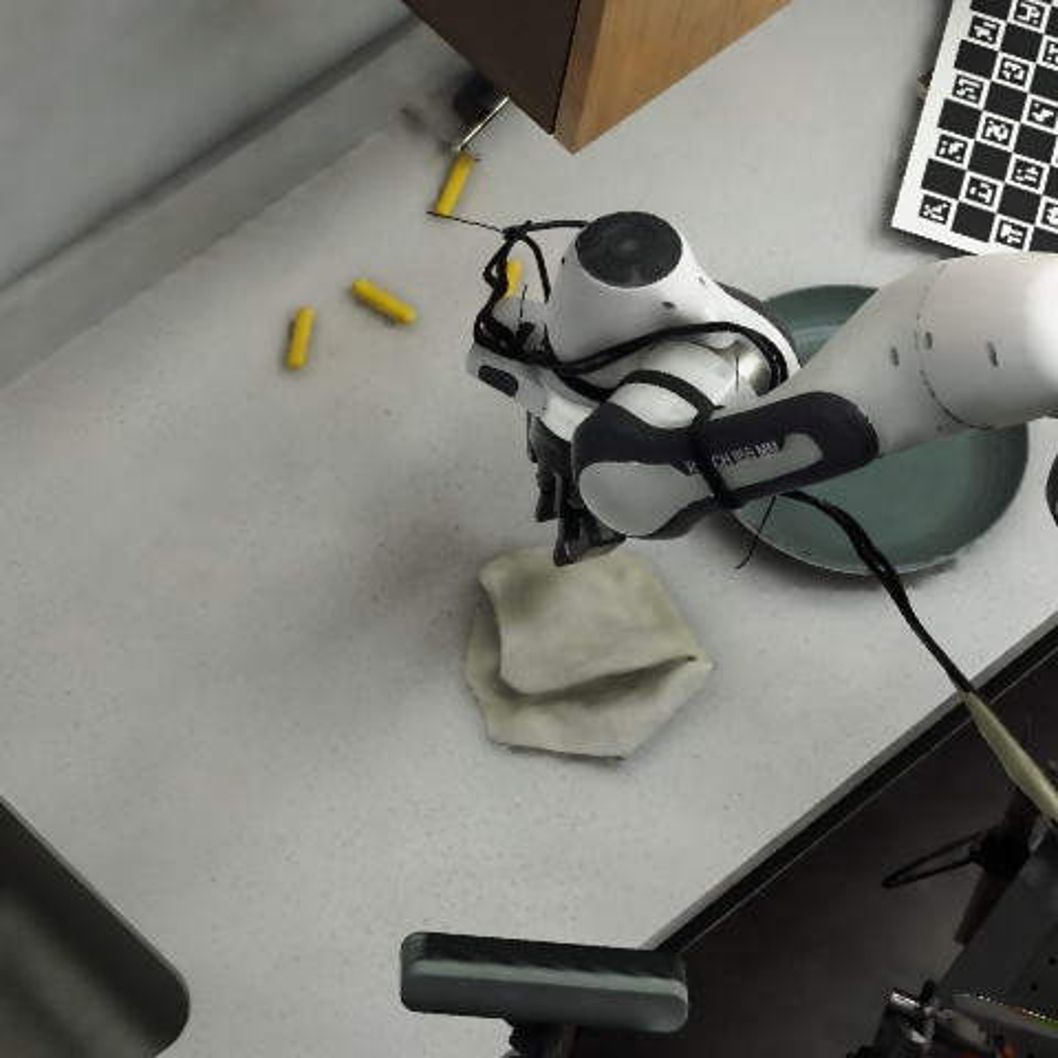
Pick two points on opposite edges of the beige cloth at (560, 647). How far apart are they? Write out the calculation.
True size ≈ 17.9 cm
Endpoints: (469, 635), (716, 669)
Apparent size = √((716 − 469)² + (669 − 635)²) = 249 px
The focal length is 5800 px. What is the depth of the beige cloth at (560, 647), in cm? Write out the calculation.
Distance from the camera = focal length × true size / apparent size = 5800 × 17.9 / 249 = 416.9 cm
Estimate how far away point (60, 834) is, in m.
3.934
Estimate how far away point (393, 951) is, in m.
3.927
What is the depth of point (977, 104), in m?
4.386
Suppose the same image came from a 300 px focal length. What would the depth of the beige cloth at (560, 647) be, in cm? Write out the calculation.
Distance from the camera = focal length × true size / apparent size = 300 × 17.9 / 249 = 21.6 cm
